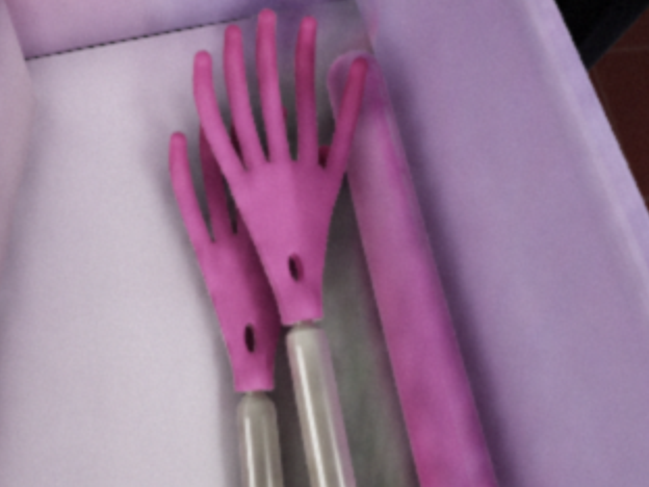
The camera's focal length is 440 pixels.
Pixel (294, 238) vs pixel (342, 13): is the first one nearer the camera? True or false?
true
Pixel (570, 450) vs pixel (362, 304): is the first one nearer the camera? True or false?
true
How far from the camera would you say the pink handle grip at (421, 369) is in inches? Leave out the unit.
3.4
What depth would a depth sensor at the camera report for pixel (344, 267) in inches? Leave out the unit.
4.2
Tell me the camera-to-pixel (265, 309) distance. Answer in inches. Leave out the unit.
3.7
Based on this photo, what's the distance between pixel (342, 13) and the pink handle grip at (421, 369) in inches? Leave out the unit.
4.0
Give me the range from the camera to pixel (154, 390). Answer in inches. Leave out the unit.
3.5
